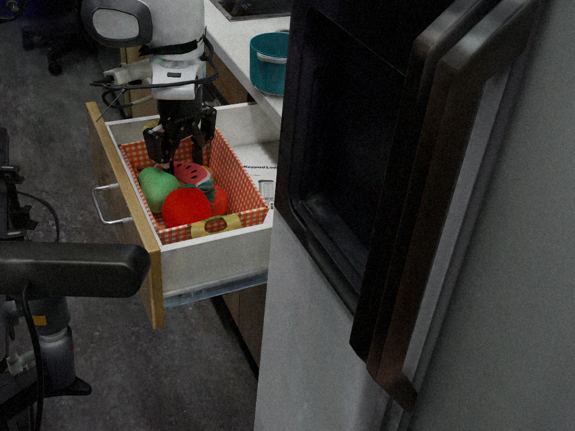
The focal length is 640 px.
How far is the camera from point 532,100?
1.232 feet

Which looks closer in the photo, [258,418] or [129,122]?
[258,418]

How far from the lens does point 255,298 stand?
1.537 metres

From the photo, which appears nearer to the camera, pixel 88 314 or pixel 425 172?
pixel 425 172

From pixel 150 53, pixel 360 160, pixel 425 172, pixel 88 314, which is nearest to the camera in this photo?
pixel 425 172

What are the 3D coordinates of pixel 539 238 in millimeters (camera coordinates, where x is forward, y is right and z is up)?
(391, 155, -14)

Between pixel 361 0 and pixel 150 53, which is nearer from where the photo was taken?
pixel 361 0

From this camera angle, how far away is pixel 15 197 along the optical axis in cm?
107.6

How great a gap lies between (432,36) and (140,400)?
1.491 meters

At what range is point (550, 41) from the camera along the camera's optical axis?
35.5 cm

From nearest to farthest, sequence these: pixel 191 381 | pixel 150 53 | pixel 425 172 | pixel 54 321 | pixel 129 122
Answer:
1. pixel 425 172
2. pixel 54 321
3. pixel 150 53
4. pixel 129 122
5. pixel 191 381

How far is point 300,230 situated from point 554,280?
367mm

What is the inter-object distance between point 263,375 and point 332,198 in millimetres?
368

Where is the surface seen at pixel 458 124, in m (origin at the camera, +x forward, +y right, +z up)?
(0.374, 0.100, 0.053)

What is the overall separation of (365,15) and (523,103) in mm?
182

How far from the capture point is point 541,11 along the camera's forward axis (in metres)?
0.351

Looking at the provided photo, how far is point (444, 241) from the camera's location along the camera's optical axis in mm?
456

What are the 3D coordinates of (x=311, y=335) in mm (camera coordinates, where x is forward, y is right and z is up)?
(758, 28, -144)

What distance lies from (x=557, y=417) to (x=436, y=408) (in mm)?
141

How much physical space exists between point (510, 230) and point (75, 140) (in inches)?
97.95

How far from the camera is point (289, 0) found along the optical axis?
1575 millimetres

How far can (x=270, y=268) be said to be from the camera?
84.3 cm

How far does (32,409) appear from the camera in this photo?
1.619 m
